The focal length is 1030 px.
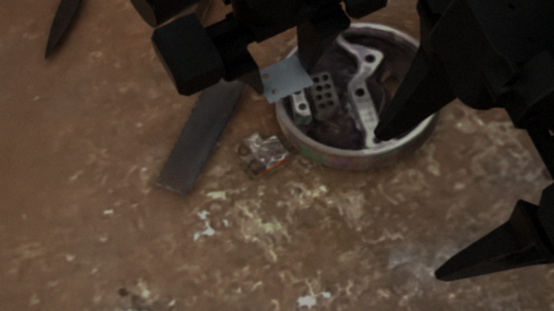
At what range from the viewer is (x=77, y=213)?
2.929 ft

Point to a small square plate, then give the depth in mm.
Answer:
(286, 85), 885 mm

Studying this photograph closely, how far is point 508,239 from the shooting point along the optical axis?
48.0 cm

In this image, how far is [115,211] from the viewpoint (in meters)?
0.891

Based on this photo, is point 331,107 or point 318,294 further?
point 331,107

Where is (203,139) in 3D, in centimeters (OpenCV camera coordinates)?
(-6.5, -1.4, 91.8)

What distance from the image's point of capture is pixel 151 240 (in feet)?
2.857

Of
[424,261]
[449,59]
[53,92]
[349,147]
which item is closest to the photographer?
[449,59]

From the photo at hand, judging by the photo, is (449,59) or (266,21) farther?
(266,21)

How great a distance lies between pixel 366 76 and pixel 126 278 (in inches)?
10.81

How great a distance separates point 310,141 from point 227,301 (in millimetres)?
157

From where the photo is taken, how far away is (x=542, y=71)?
418 mm

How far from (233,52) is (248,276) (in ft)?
0.607

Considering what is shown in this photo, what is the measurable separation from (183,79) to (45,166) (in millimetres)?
206

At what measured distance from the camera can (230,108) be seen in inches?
36.76

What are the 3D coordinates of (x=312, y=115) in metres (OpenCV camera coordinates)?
(0.031, -0.035, 0.900)

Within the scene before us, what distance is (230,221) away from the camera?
0.874 metres

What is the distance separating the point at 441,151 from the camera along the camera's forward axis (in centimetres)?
89.2

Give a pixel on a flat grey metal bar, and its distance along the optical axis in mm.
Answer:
[220,109], 934 mm
